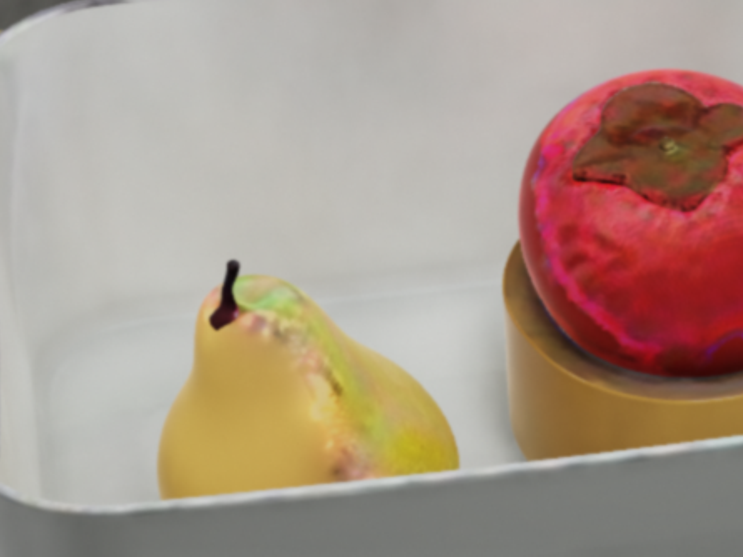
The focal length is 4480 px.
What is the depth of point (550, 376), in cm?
112.4
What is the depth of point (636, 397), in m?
1.108
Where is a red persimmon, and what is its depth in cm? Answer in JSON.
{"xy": [680, 189], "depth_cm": 110.2}
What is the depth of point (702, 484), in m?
1.023
